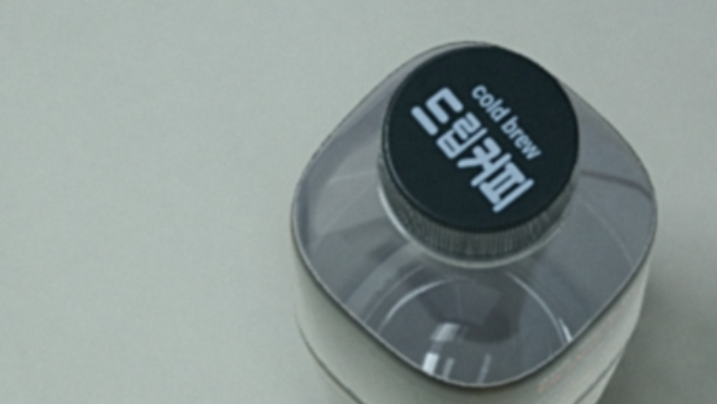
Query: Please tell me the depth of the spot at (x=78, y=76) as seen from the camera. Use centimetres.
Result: Roughly 107.5 centimetres
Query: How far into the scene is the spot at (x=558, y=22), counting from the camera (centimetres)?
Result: Roughly 107.9 centimetres
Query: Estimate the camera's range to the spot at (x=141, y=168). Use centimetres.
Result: Roughly 106.8 centimetres
